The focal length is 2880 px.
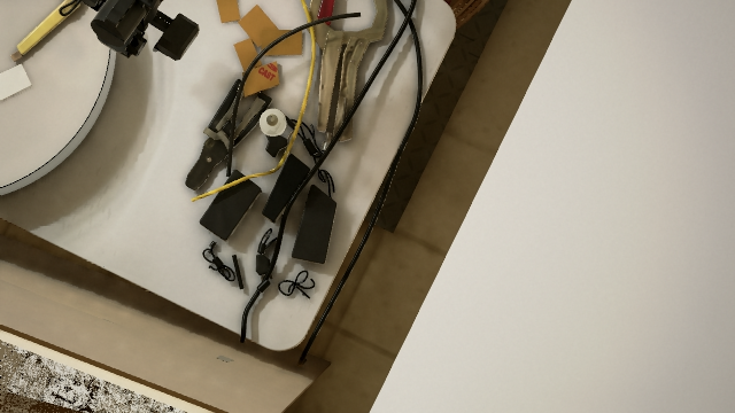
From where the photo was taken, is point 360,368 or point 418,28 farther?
point 360,368

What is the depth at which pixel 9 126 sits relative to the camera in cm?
449.5

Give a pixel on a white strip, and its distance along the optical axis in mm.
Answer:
(10, 86), 4497 mm

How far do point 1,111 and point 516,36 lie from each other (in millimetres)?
1160

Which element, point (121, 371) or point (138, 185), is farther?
point (138, 185)

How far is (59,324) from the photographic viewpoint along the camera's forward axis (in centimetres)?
366.2

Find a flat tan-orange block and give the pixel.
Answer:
(254, 82)

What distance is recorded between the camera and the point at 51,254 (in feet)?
17.169

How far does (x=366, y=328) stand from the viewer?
5.230 meters

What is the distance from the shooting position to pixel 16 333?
3.324 metres

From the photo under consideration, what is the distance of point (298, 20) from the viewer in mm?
4516

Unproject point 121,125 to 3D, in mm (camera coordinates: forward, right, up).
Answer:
(4500, -385, 127)

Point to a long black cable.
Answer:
[324, 156]

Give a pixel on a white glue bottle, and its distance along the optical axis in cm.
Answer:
(273, 130), 445.5 cm

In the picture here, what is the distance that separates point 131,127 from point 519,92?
100.7 centimetres

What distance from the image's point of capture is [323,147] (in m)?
4.484

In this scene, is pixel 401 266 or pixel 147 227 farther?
pixel 401 266

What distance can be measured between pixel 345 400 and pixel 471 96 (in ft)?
1.975

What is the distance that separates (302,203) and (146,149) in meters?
0.259

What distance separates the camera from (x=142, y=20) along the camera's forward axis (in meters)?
4.196

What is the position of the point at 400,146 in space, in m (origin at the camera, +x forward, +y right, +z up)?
(4.498, 0.051, 0.094)
